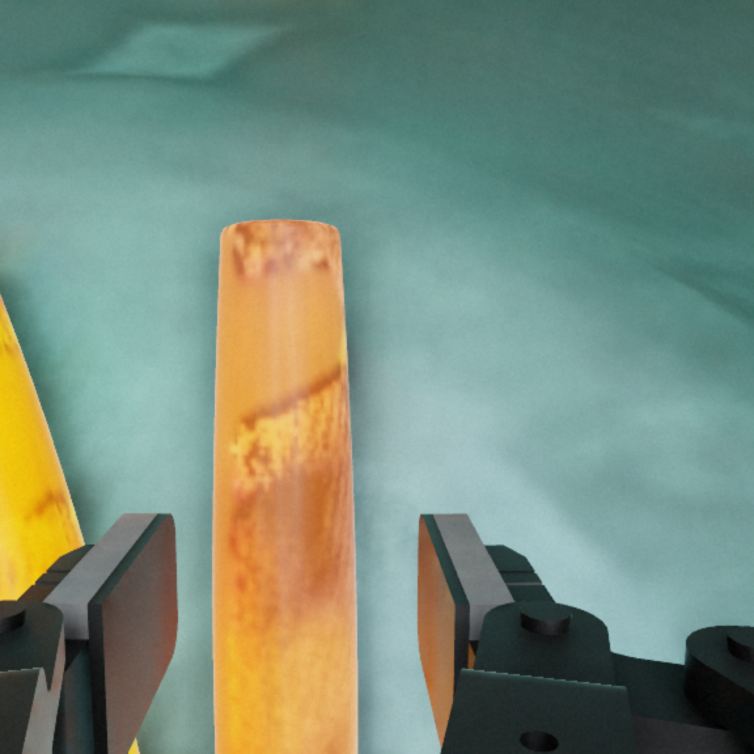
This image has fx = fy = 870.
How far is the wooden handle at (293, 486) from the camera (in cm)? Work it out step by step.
Actual span ≈ 2.6 cm
Endpoints: (213, 486), (353, 486)
Span in the image = 353 − 213 = 140 px
Depth = focal length × actual span / span in the image = 870 × 2.6 / 140 = 16.2 cm
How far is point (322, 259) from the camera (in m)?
0.157
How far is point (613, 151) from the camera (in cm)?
14.4
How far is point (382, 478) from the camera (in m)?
0.181
